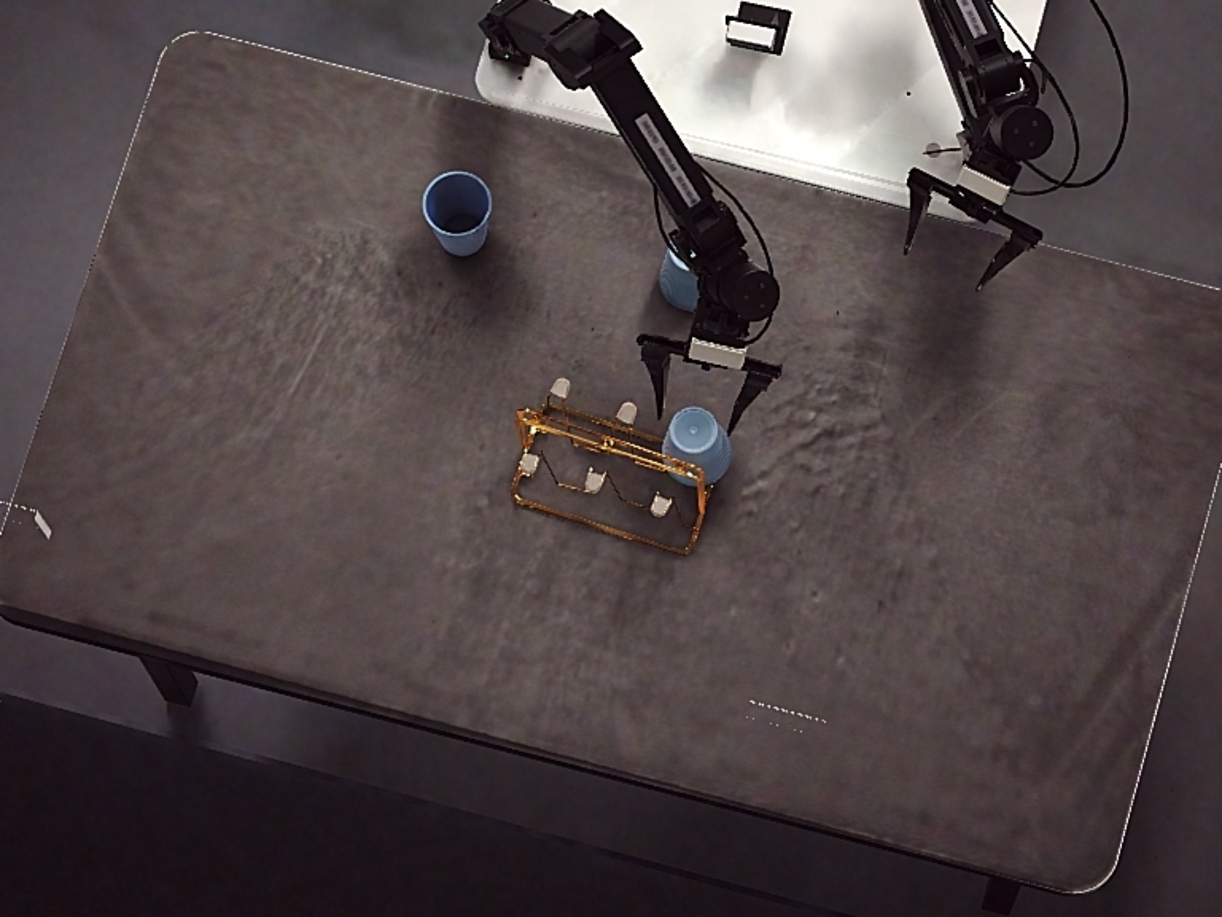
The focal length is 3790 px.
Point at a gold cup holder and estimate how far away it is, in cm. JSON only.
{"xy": [594, 481], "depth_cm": 446.3}
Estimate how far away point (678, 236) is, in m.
4.396
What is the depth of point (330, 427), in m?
4.641
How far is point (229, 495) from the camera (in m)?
4.620
